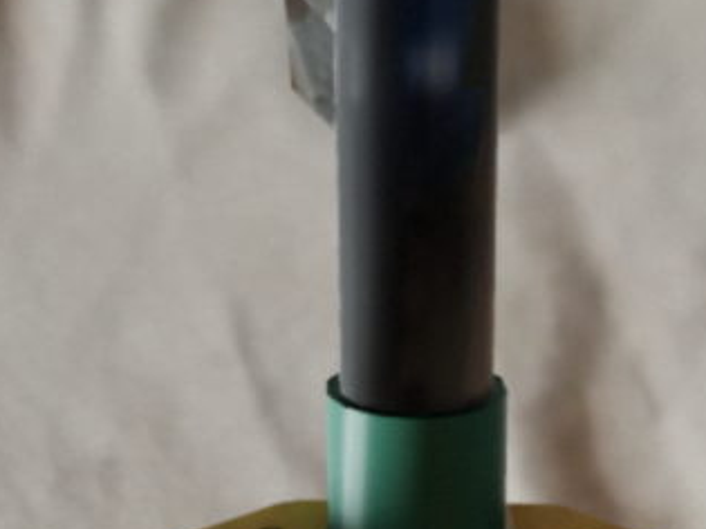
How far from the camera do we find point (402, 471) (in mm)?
77

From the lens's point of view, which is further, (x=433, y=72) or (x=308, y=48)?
(x=308, y=48)

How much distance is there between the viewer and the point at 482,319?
0.078 metres

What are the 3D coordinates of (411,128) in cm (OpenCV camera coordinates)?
(0.4, -1.0, 7.3)

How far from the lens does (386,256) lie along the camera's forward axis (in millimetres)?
75

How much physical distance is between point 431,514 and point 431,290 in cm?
1.8

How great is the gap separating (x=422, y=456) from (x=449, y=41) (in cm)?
3.1

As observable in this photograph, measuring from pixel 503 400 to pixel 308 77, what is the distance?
0.153 m

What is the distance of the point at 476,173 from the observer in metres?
0.075

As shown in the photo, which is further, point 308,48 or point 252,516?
point 308,48

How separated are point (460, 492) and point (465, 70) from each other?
3.2cm

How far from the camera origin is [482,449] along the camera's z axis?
3.08 inches

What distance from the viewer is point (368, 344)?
7.7 cm

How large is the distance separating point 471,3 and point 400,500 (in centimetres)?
3.8

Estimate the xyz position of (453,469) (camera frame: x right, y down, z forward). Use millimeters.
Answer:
(8, 16, 77)

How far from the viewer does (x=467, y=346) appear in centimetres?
7.7

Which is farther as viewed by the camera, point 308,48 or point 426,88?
point 308,48

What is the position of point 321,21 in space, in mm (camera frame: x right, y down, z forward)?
(-7, -52, 216)

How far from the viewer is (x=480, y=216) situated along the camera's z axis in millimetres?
76

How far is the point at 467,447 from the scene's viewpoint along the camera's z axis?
3.03 inches
